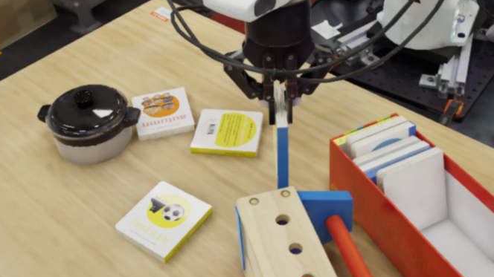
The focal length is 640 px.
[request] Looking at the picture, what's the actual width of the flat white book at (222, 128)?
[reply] Around 100 millimetres
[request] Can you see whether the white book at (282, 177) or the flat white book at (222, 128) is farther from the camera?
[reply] The flat white book
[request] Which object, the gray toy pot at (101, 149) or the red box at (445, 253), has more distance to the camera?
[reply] The gray toy pot
